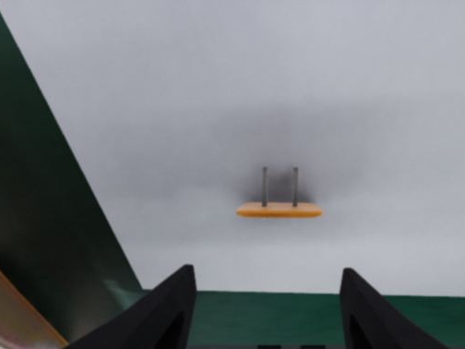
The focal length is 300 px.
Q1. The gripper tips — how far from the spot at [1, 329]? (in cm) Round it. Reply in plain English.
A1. It's 18 centimeters.

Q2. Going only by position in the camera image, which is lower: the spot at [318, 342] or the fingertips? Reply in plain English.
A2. The spot at [318, 342] is lower in the camera image.

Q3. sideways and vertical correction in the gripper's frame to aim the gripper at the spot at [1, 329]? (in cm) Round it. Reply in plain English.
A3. Move the gripper 16 centimeters to the left and 8 centimeters down.

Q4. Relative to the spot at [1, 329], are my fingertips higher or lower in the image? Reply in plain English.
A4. The fingertips are higher in the image.

